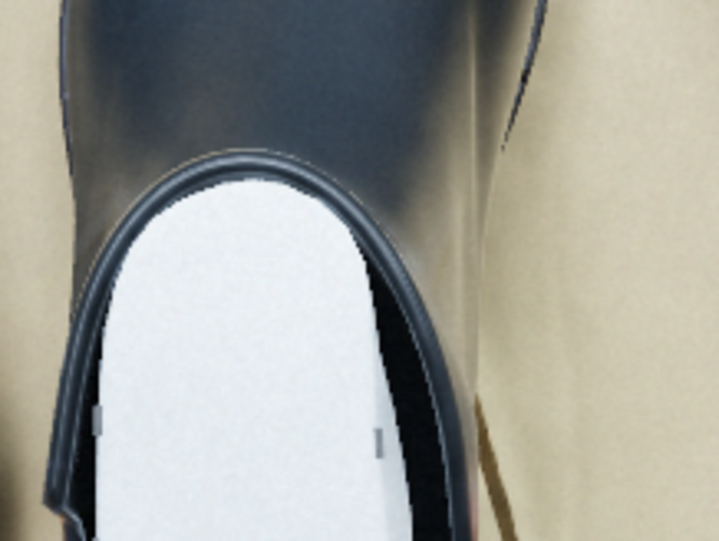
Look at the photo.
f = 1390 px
> is the surface at (298,407) closer than 30 cm to the camera
[1] No
[2] Yes
2
> What distance is the surface at (301,483) from the camera at?
[1] 13.4 cm
[2] 34.3 cm
[3] 21.4 cm
[4] 54.8 cm
1
> From this vantage point, how far off is the surface at (522,18)?
[1] 91.9 cm
[2] 59.9 cm
[3] 25.4 cm
[4] 39.0 cm
3
> The surface at (611,509) is further than the surface at (169,258) by how much?
[1] 30.3 cm
[2] 15.7 cm
[3] 8.1 cm
2
